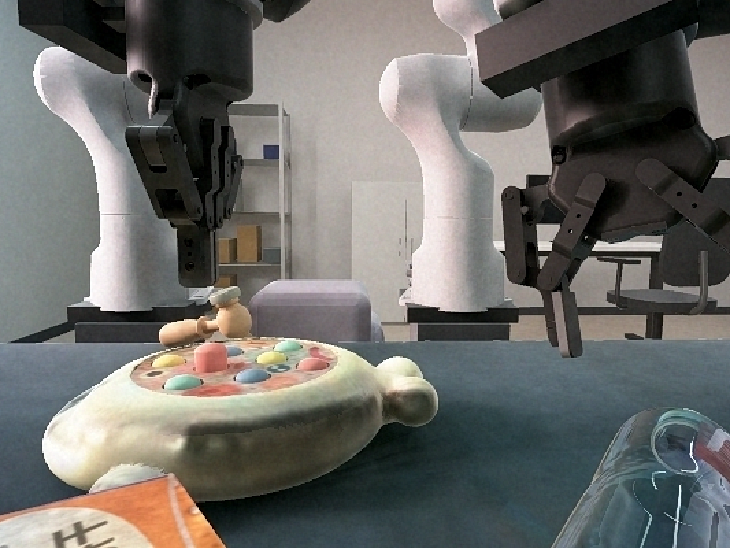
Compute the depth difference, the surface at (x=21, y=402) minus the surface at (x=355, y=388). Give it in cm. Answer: My estimate is 10.2 cm.
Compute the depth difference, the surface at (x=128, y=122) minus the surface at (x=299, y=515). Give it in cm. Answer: My estimate is 49.5 cm.
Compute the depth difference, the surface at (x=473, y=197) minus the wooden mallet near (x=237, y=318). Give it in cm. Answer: My estimate is 18.4 cm.
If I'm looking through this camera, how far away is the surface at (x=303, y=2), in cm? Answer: It's 42.7 cm away.
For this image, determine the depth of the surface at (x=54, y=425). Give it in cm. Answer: Looks like 30.4 cm.
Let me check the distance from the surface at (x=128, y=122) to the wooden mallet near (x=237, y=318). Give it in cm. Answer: Roughly 41.0 cm in a straight line.
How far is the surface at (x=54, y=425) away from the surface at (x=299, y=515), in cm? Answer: They're about 16.5 cm apart.
